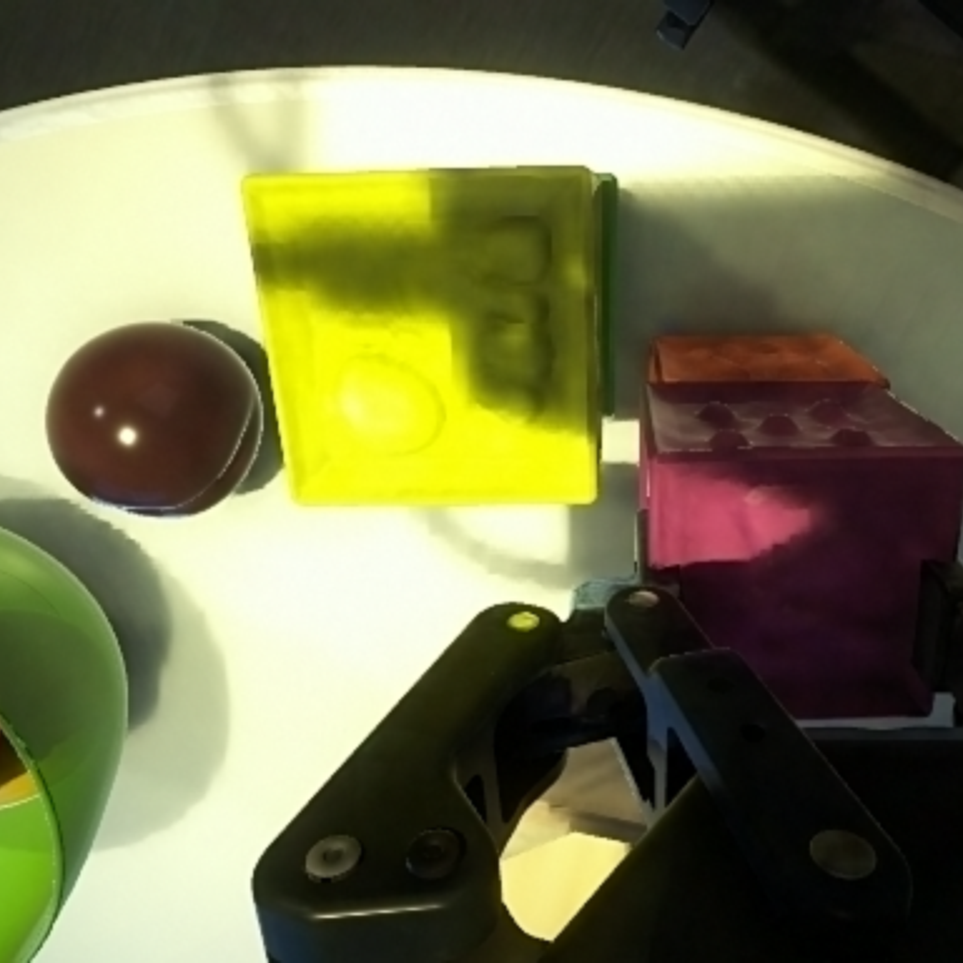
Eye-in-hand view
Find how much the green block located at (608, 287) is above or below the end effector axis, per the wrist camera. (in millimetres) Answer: 52 mm up
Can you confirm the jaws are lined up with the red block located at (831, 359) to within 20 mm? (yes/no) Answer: no
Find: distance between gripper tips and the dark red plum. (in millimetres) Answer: approximately 153 mm
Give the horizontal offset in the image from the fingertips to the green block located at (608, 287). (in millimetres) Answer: 35 mm left
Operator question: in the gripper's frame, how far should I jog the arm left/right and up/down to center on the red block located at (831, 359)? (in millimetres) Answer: 24 mm right / 30 mm up
